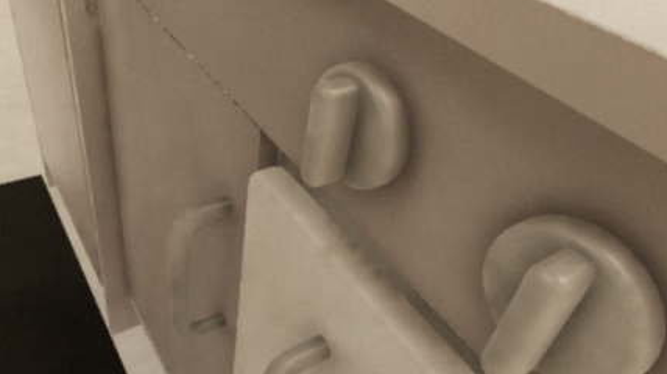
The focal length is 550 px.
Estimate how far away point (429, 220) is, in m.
0.15
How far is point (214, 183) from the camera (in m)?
0.28
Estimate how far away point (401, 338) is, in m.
0.15
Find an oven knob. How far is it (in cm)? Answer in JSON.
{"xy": [543, 278], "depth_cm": 9.8}
